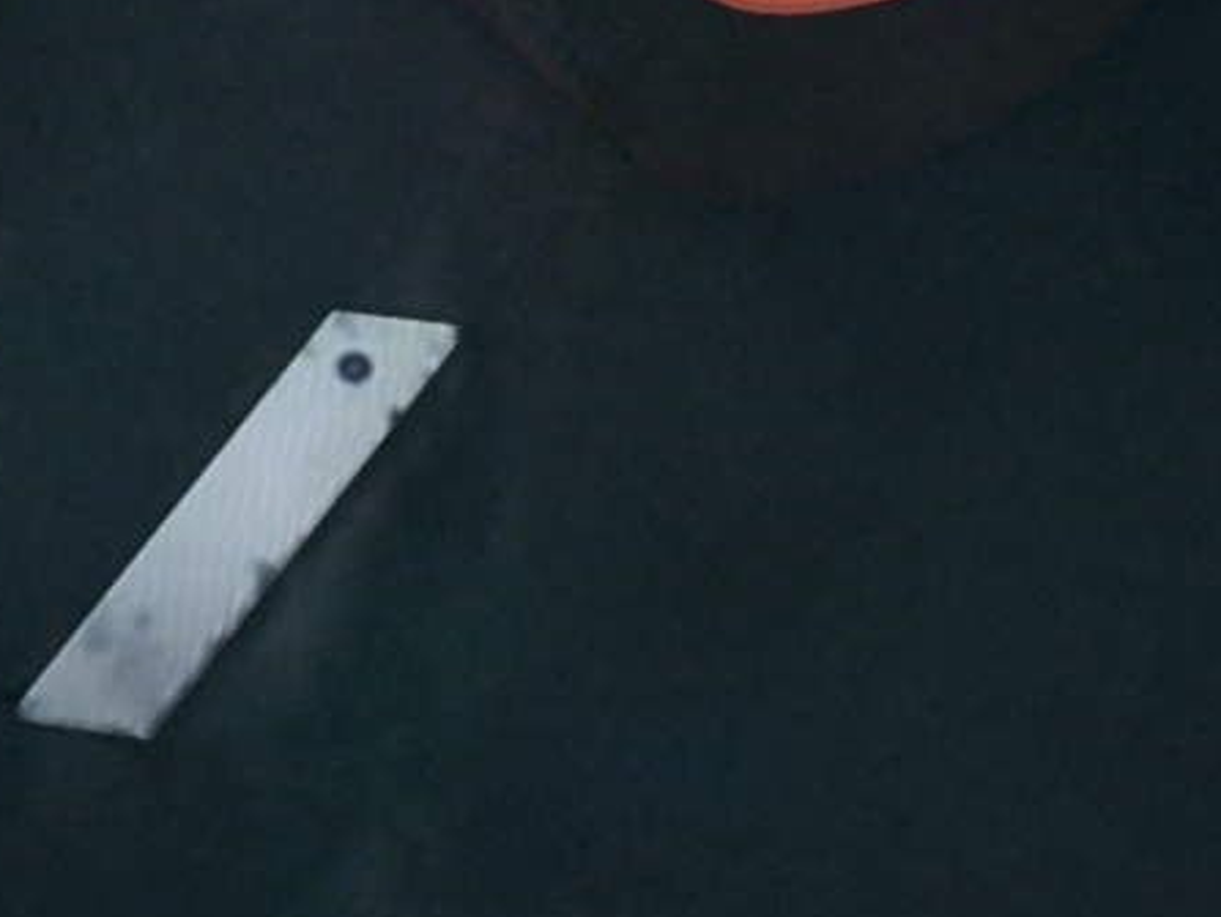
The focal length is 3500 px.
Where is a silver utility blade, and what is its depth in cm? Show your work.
Pixel: (305, 444)
Edge pixels: (79, 727), (405, 320)
Apparent span = √((405 - 79)² + (727 - 320)²) = 521 px
True span ≈ 7.9 cm
Depth = focal length × true span / apparent span = 3500 × 7.9 / 521 = 53.1 cm
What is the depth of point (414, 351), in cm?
51.7
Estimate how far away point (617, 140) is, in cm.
53.1
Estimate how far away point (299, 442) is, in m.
0.510
